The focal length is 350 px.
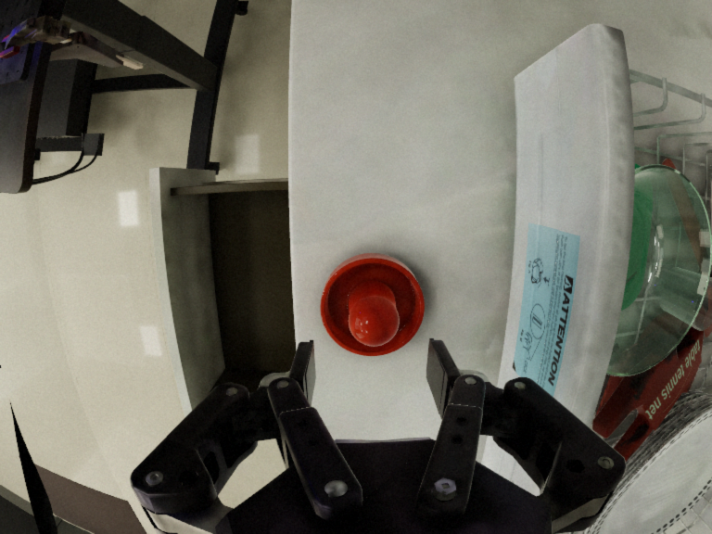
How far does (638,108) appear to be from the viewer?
22.5cm

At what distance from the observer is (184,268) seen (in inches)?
20.95

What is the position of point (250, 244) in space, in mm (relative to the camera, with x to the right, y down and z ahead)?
(-196, -42, 640)

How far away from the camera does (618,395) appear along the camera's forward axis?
0.24m

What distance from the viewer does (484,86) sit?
0.23 m

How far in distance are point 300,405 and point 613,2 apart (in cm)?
40.1

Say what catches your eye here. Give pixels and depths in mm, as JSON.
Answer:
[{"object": "white wire dish rack", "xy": [570, 260], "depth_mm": 149}]

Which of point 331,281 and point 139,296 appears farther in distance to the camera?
point 139,296

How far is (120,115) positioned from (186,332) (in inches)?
39.26

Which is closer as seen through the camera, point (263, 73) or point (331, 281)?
point (331, 281)

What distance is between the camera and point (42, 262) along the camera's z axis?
1136 mm

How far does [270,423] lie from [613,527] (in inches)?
18.65

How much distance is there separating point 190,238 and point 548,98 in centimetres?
55.2

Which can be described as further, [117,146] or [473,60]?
[117,146]

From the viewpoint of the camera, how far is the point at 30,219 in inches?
42.96

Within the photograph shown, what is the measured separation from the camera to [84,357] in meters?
1.24

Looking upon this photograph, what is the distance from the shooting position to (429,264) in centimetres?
26.0

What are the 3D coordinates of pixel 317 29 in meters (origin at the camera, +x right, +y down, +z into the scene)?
(-0.028, -0.176, 0.220)
